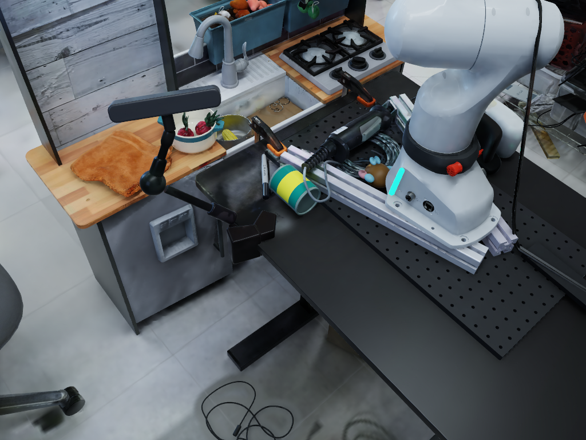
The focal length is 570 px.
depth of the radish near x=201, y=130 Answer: Approximately 4.6 feet
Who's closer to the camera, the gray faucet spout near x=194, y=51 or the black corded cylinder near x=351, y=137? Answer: The black corded cylinder
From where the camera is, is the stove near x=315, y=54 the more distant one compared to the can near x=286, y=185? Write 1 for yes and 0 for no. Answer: 1
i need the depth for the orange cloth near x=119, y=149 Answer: Approximately 4.5 feet
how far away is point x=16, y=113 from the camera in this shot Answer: Approximately 7.6 feet
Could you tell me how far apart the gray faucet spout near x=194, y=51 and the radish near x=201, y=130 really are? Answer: Approximately 0.7 feet
